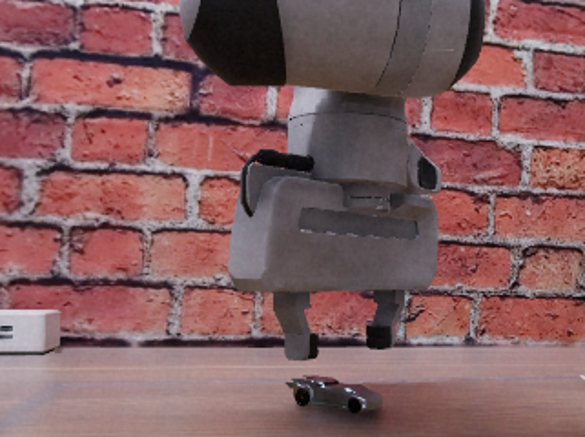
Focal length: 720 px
Input: Report the depth difference of the point at (61, 60) with respect to the point at (409, 255).
Output: 37.9 cm
Input: Find the depth of the white box seen at (33, 330).
Output: 82.4 cm
Input: Is the distance from the camera to the point at (57, 37) greater than the distance to the point at (217, 426)? Reply YES or NO.
Output: YES
Input: closer to camera: the point at (372, 190) or the point at (148, 182)?
Output: the point at (372, 190)
